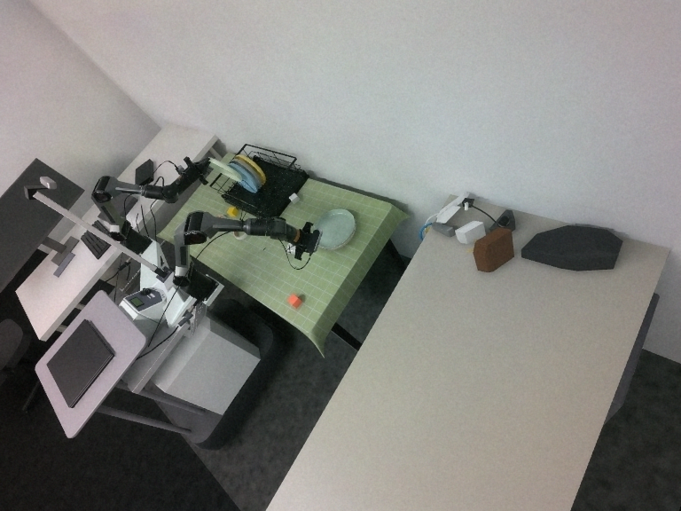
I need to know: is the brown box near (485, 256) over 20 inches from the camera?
yep
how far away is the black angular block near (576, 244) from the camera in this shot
about 37.5 inches
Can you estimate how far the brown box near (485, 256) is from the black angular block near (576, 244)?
about 8.7 inches
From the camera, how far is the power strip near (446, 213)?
about 45.9 inches
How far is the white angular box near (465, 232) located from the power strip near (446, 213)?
about 3.7 inches
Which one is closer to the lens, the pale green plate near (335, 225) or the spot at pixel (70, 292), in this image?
the pale green plate near (335, 225)
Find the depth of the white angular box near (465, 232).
about 43.8 inches
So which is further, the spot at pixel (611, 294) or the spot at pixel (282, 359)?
the spot at pixel (282, 359)
